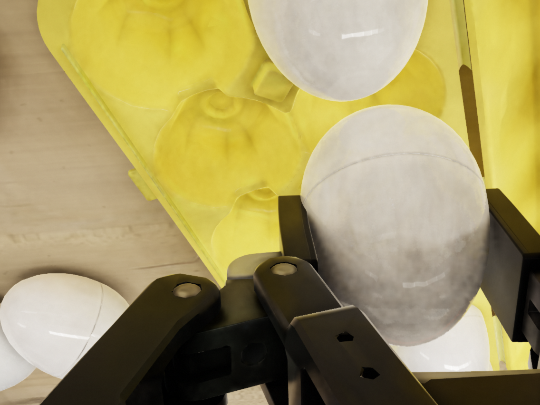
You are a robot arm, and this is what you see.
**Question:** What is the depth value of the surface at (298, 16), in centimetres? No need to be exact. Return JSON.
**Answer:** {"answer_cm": 14}

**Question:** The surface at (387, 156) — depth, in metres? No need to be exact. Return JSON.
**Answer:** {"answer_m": 0.15}

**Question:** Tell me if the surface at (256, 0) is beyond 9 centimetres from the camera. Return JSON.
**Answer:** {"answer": true}

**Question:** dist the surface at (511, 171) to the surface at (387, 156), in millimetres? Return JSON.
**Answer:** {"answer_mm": 117}

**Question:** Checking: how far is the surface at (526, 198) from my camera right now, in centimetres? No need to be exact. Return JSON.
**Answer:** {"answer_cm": 27}

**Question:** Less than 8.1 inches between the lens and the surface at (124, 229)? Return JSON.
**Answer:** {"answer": false}

